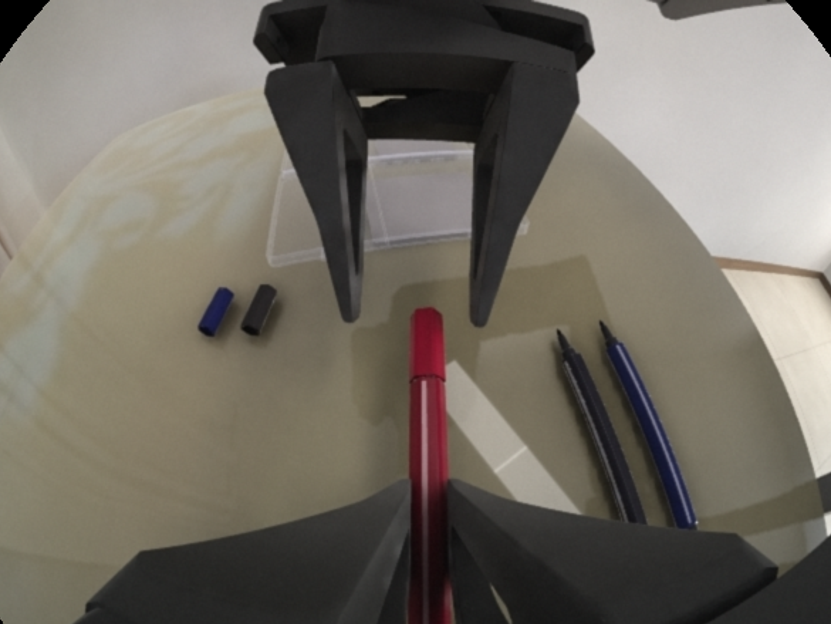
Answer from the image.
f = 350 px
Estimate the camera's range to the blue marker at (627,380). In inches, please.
About 6 inches.
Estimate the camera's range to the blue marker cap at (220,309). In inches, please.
About 6 inches.
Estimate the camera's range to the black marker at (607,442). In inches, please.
About 5 inches.
